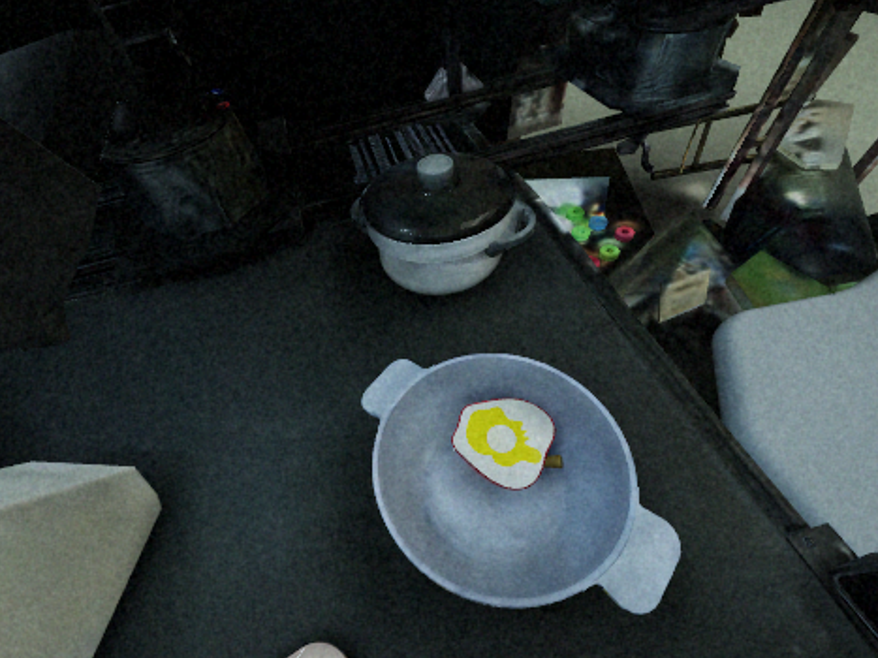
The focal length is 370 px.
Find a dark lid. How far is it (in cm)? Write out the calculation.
Pixel: (423, 196)
Edge pixels: (360, 198), (517, 198)
Size in pixels = 517 - 360 = 157 px
Actual size ≈ 11.8 cm
Distance = focal length * actual size / size in pixels = 370 * 11.8 / 157 = 27.8 cm
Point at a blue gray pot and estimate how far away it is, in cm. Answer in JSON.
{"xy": [465, 534], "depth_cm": 20.1}
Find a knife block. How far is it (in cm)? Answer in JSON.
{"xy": [0, 581], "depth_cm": 15.2}
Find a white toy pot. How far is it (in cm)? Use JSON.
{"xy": [439, 262], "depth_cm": 26.5}
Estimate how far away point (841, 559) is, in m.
0.176
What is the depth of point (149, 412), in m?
0.280
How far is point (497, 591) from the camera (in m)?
0.165
